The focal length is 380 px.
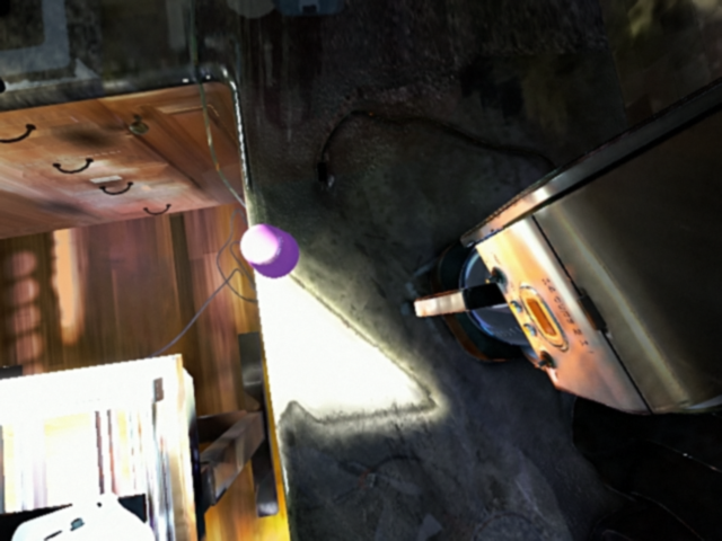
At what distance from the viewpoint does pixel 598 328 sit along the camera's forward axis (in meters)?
0.25

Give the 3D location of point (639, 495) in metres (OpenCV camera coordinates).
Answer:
(0.399, 0.323, 0.544)

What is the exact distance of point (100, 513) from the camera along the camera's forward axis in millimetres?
601

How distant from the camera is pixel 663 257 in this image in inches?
9.44

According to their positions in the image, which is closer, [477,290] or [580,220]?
[580,220]

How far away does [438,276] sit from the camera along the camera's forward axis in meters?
0.57

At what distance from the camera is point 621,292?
244 millimetres

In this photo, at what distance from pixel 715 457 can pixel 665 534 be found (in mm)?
145

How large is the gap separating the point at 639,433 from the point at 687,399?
0.38 m

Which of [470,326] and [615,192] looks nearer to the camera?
[615,192]

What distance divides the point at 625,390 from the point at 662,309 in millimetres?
61

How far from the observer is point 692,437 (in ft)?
1.55

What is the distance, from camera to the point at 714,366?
234 millimetres

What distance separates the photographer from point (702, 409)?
254mm

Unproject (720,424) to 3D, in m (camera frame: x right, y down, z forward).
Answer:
(0.428, 0.184, 0.452)

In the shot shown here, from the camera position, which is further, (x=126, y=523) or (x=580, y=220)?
(x=126, y=523)

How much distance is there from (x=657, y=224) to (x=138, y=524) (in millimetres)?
778

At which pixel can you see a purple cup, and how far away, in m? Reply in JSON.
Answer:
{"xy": [270, 255], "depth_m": 0.504}
